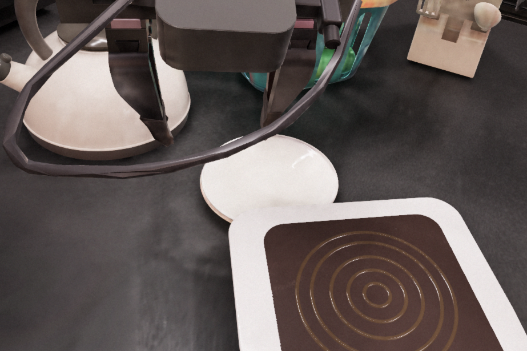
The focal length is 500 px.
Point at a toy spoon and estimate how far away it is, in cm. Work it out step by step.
Location: (490, 13)
Endpoints: (479, 2), (493, 26)
Size in the image = √((493 - 479)² + (26 - 2)²) = 28 px
Real size ≈ 2.7 cm
Distance = focal length · real size / size in the image = 500 · 2.7 / 28 = 48.2 cm
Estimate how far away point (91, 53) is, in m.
0.345
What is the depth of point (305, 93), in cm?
47.5
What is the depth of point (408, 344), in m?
0.250
